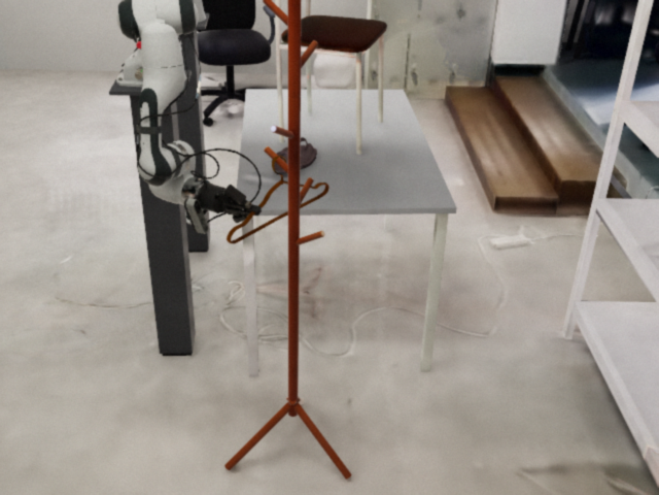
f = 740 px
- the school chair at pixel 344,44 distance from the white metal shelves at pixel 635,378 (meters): 1.6
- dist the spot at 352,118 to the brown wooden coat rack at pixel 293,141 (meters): 1.3
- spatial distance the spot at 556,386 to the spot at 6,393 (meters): 2.1
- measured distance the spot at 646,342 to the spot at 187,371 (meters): 1.8
